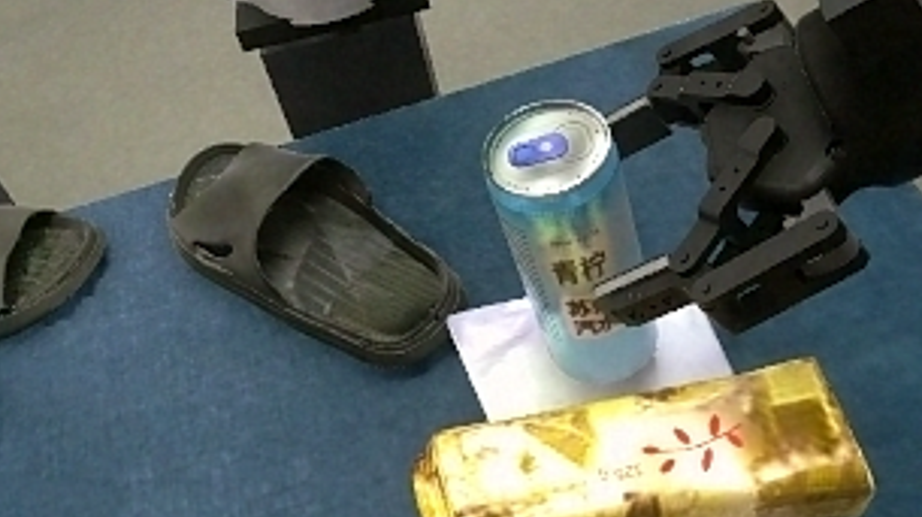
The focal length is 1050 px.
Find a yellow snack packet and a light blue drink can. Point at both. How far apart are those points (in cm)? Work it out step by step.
Yellow snack packet: at (717, 470), depth ≈ 41.7 cm
Light blue drink can: at (560, 182), depth ≈ 41.6 cm
Difference across the image ≈ 13.1 cm
Depth difference = 41.7 − 41.6 = 0.1 cm
Distance = √(difference across the image² + depth difference²) = √(13.1² + 0.1²) = 13.1 cm
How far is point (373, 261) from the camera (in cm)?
69.7
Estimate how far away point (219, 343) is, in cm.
69.4
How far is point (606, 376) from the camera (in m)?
0.499
